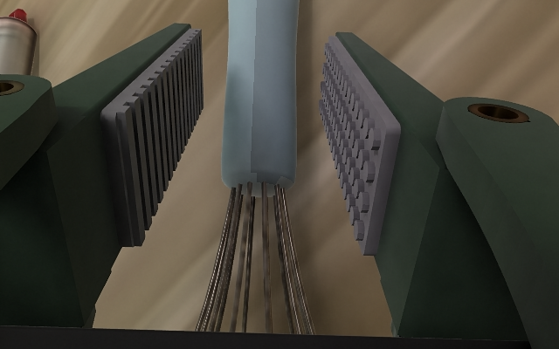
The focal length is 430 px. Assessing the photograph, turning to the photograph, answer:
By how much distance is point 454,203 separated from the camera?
44 millimetres

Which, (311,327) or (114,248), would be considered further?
(311,327)

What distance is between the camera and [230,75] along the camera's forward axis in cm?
12.8

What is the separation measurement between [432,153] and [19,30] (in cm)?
26.2

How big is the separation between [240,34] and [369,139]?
0.271 ft

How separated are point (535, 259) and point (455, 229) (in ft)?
0.073

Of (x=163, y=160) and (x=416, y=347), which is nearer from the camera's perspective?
(x=416, y=347)

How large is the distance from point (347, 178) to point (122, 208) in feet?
0.131

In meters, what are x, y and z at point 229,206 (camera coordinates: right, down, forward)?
(-0.014, 0.009, 0.118)

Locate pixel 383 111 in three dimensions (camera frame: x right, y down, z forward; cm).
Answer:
(1.5, -0.9, 6.1)

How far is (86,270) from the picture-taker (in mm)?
52

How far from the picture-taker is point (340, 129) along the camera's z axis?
0.088 meters

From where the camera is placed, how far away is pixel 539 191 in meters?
0.030

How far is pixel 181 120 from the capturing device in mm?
92

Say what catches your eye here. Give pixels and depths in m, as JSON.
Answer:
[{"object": "light blue handled whisk", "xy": [258, 168], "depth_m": 0.114}]

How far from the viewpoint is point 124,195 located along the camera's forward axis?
0.060m

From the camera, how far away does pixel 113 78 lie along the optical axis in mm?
65

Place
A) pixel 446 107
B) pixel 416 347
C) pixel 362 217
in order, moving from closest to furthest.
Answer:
1. pixel 416 347
2. pixel 446 107
3. pixel 362 217
